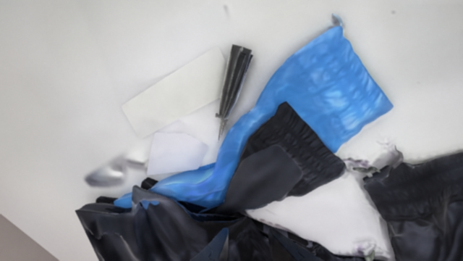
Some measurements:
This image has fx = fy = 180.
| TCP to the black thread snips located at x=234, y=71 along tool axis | 6.4 cm. |
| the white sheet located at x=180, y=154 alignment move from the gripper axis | 8.6 cm to the left, 3.5 cm up. |
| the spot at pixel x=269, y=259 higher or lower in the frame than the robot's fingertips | Lower. |
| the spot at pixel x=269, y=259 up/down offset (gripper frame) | 8.5 cm down. |
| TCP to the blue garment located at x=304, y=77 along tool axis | 5.3 cm. |
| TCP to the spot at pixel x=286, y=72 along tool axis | 5.6 cm. |
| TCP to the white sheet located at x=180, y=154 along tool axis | 10.6 cm. |
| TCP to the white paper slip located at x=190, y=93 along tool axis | 9.4 cm. |
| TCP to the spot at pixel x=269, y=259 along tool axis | 5.9 cm. |
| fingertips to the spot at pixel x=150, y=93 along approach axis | 10.4 cm. |
